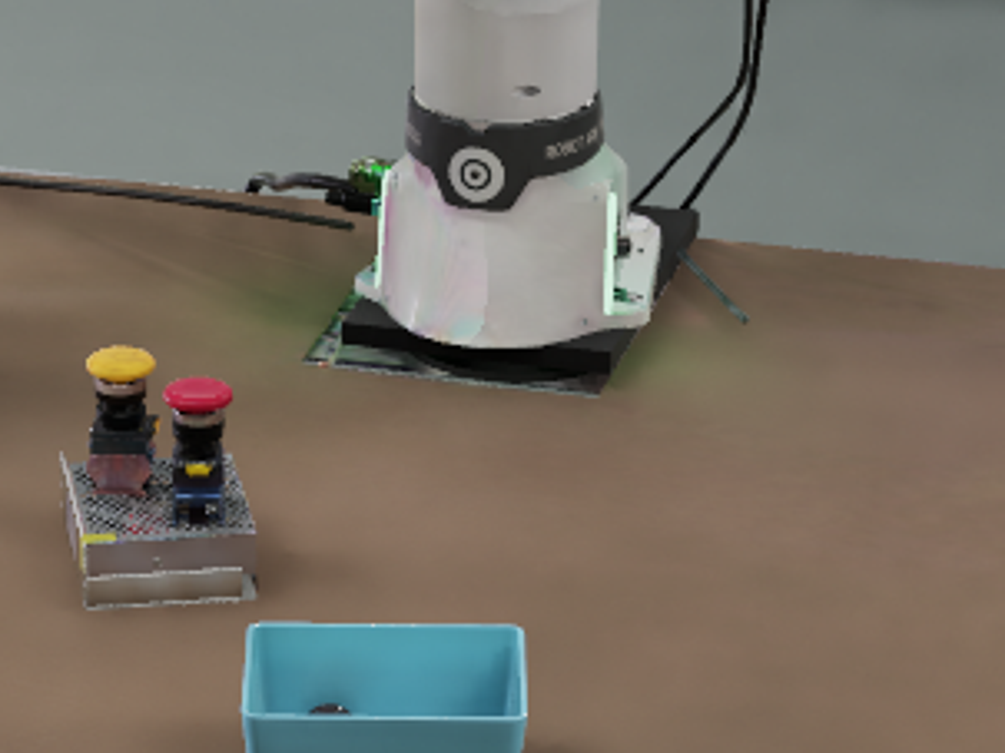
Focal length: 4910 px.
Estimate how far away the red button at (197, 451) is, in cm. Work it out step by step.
Real size ≈ 8.4 cm
Opposite edges: (197, 378), (197, 526)
Size in the image = 526 - 378 = 148 px
Distance = focal length × real size / size in the image = 4910 × 8.4 / 148 = 278.7 cm
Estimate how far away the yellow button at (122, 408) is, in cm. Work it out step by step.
Real size ≈ 8.3 cm
Opposite edges: (122, 348), (122, 493)
Size in the image = 493 - 348 = 145 px
Distance = focal length × real size / size in the image = 4910 × 8.3 / 145 = 281.1 cm
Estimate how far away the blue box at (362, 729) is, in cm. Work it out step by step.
Real size ≈ 14.0 cm
Opposite edges: (242, 729), (523, 729)
Size in the image = 523 - 242 = 281 px
Distance = focal length × real size / size in the image = 4910 × 14.0 / 281 = 244.6 cm
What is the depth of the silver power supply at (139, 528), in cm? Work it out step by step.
Real size ≈ 10.6 cm
Opposite edges: (66, 533), (251, 522)
Size in the image = √((251 - 66)² + (533 - 522)²) = 185 px
Distance = focal length × real size / size in the image = 4910 × 10.6 / 185 = 281.3 cm
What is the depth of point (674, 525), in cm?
281.7
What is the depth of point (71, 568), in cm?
279.7
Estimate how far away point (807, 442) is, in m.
2.911
